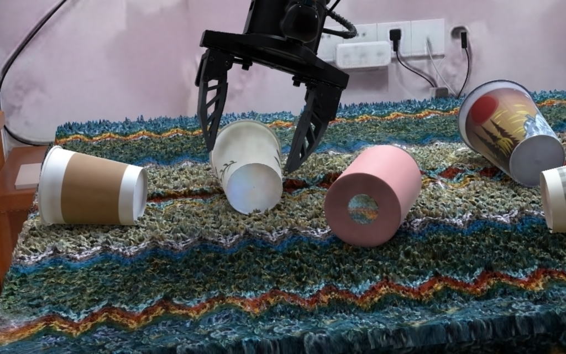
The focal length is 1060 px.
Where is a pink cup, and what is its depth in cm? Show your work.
Pixel: (350, 209)
Endpoints: (341, 173), (405, 216)
Apparent size = √((405 - 341)² + (216 - 173)²) = 77 px
Actual size ≈ 6.5 cm
Depth = focal length × actual size / apparent size = 1060 × 6.5 / 77 = 89.5 cm
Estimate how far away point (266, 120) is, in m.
1.369
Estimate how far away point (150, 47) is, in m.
2.588
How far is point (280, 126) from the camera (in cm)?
131.7
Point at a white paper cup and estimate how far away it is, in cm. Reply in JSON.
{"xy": [251, 147], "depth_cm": 100.2}
